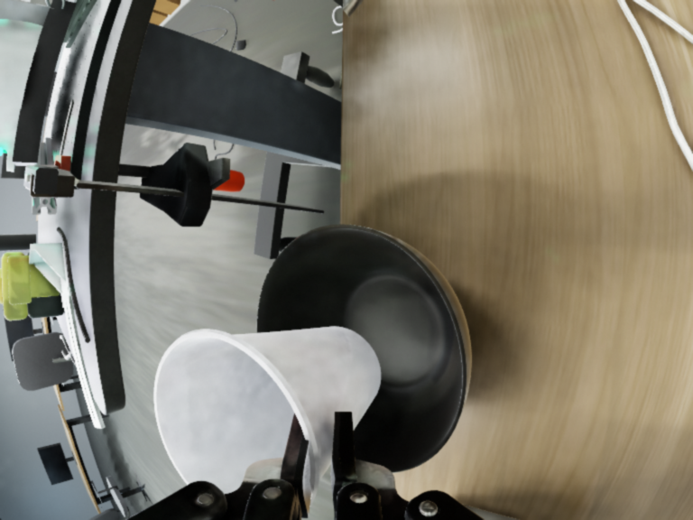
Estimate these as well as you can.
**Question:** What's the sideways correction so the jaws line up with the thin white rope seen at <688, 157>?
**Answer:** Right 8.7in.

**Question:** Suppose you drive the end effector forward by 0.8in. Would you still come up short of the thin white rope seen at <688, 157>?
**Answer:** Yep.

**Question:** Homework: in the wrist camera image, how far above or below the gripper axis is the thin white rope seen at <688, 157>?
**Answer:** Up 4.9in.

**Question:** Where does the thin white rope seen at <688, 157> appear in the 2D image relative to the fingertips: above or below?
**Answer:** Above.

